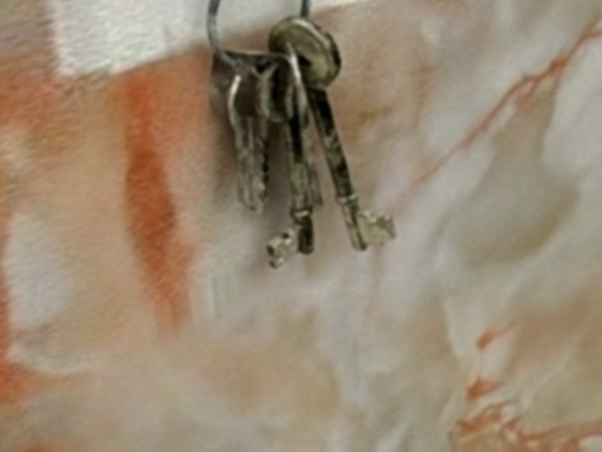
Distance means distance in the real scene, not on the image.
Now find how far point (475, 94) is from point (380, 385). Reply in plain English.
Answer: My estimate is 11.2cm.
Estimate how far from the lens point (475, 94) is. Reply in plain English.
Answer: Roughly 35.2cm from the viewpoint.
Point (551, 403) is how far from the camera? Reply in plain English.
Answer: Maybe 47.2cm.
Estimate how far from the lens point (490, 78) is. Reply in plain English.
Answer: Depth: 35.3cm.
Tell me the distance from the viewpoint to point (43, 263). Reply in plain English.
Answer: Its depth is about 27.5cm.
